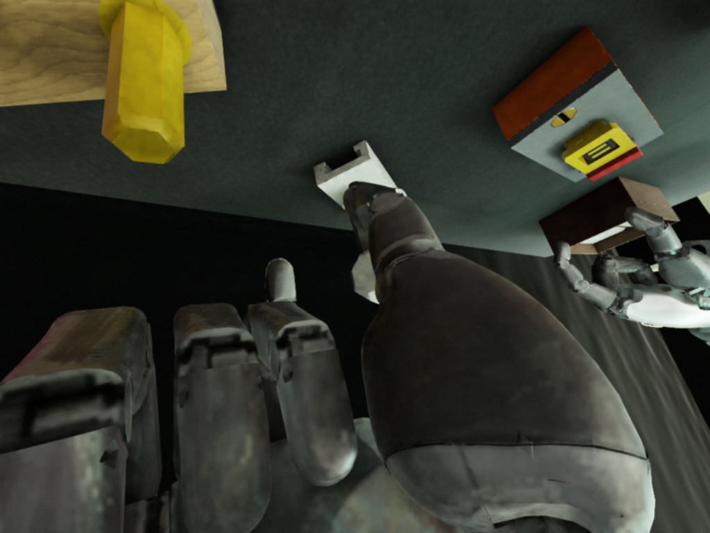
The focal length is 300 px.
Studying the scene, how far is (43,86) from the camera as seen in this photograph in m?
0.128

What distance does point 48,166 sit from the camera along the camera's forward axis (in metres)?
0.222

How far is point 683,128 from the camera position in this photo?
1.169ft

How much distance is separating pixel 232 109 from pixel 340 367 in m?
0.207

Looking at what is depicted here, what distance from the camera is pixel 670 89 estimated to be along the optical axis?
0.288 meters

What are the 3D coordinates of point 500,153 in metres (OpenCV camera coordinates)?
(0.156, -0.121, 0.325)

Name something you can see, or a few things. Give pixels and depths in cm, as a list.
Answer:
- screwdriver [148, 135]: 9.7 cm
- case [569, 70]: 21.5 cm
- cover [603, 106]: 22.4 cm

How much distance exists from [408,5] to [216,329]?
20.5cm

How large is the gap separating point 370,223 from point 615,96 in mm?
234

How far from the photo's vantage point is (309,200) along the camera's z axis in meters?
0.331

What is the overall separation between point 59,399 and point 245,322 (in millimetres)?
58

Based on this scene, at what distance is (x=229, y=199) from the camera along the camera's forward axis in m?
0.301

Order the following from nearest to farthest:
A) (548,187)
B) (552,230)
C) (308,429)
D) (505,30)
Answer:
(308,429)
(505,30)
(548,187)
(552,230)

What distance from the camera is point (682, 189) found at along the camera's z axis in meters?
0.543

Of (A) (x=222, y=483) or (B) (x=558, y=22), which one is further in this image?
(B) (x=558, y=22)

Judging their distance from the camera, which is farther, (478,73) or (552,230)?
(552,230)

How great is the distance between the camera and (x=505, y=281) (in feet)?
0.208

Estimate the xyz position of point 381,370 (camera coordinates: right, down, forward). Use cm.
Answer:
(0.5, 1.9, 5.7)
